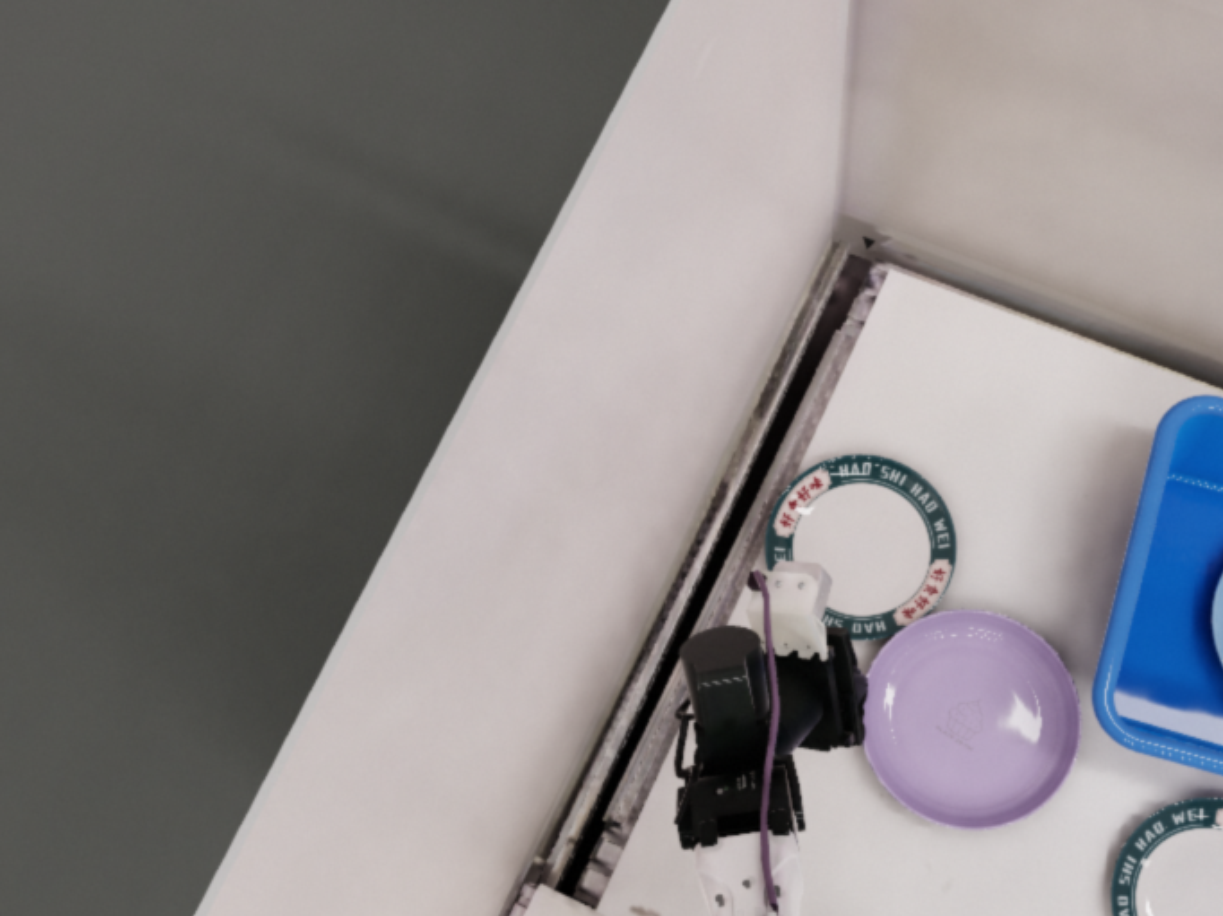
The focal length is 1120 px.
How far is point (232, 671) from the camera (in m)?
1.910
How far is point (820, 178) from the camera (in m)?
1.028
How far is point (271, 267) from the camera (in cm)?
206.8
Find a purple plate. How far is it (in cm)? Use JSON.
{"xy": [983, 737], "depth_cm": 103.3}
